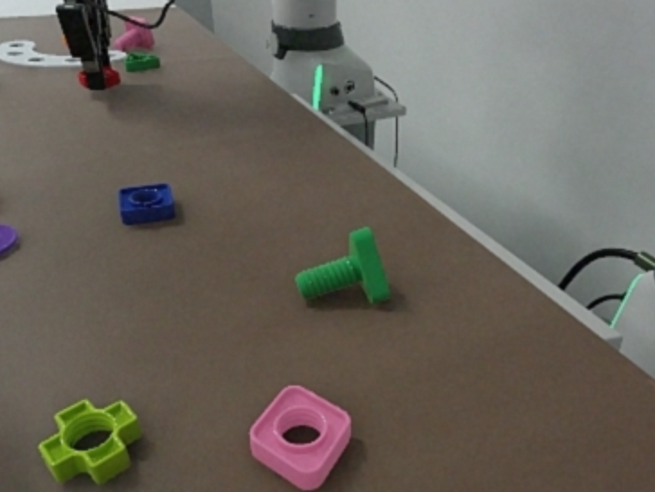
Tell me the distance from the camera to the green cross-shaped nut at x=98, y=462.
~26.2 centimeters

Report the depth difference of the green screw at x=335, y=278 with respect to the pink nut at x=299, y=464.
~11.8 centimeters

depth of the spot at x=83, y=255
~44.2 centimeters

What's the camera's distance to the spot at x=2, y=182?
~54.4 centimeters

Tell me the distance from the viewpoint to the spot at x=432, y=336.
~36.3 centimeters

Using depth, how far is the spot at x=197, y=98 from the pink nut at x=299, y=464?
~59.2 centimeters

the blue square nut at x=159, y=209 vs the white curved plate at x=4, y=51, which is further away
the white curved plate

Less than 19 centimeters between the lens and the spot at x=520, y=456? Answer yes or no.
no

